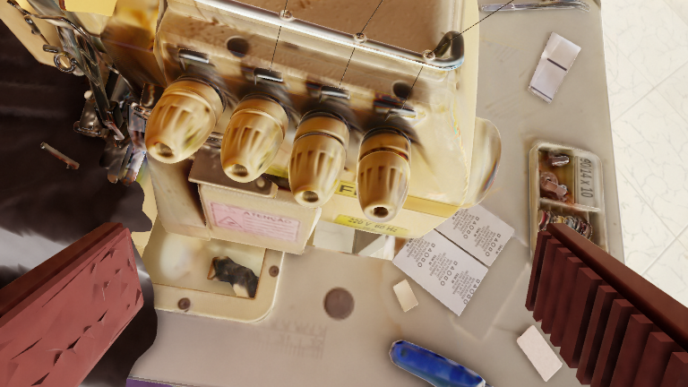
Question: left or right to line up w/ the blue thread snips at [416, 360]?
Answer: Pretty sure it's right.

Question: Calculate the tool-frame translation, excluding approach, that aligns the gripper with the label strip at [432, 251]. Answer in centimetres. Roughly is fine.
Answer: The sideways and vertical offset from the gripper's axis to the label strip at [432, 251] is 8 cm to the right and 12 cm down.

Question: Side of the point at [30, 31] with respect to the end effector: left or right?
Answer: I'd say left.

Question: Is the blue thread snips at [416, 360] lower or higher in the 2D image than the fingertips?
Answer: In the 2D image, the blue thread snips at [416, 360] appears lower than the fingertips.

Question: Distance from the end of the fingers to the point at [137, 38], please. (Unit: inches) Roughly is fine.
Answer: I estimate 5 in.

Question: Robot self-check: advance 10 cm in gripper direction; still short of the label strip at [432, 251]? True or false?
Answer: True

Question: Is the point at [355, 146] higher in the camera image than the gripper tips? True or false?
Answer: True.

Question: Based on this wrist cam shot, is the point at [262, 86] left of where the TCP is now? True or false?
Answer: True

